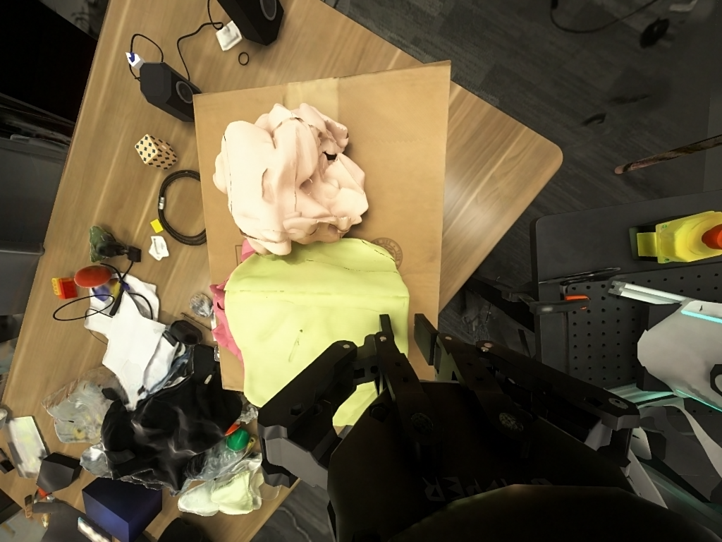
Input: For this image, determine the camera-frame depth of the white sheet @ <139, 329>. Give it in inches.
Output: 26.3 in
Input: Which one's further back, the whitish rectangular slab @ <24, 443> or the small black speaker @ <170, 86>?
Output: the whitish rectangular slab
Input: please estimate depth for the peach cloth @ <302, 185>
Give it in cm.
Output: 23.6 cm
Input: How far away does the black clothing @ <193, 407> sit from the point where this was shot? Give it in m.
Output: 0.620 m
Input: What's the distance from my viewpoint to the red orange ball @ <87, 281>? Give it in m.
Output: 0.646 m
